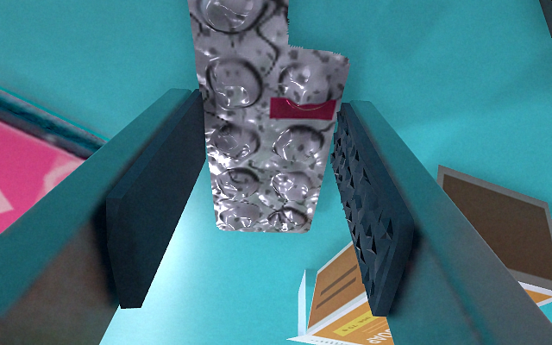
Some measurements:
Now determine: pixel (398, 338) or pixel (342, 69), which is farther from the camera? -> pixel (342, 69)
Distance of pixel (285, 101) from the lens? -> roughly 9.0 cm
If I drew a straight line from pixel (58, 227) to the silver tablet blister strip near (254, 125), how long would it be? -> roughly 6.2 cm
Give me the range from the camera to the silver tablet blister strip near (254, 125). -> roughly 9.6 cm
